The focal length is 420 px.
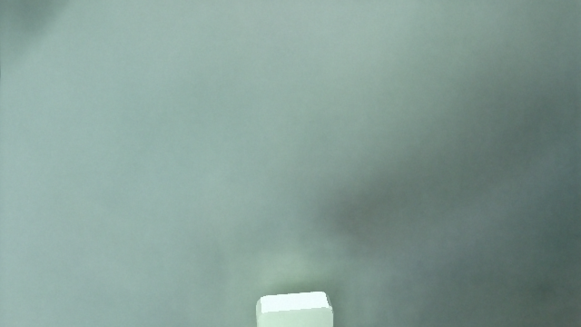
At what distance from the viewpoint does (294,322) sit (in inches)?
6.39

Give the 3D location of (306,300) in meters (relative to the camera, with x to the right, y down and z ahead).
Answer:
(0.006, 0.054, 0.166)

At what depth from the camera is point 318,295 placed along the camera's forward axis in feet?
0.56

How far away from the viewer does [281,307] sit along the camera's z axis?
0.532 ft

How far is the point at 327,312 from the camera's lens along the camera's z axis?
0.16 meters

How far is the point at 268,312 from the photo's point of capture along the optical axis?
161 millimetres

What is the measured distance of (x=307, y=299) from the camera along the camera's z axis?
0.17 metres

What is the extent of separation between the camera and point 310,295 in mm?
169

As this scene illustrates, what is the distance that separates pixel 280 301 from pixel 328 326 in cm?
2.1

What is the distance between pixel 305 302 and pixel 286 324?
0.01 m

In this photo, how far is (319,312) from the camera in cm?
16.2

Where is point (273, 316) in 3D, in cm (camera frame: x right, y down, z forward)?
(-0.6, 5.9, 16.1)

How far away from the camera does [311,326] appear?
164 millimetres

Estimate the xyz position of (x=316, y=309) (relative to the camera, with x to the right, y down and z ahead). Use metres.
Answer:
(0.010, 0.056, 0.162)
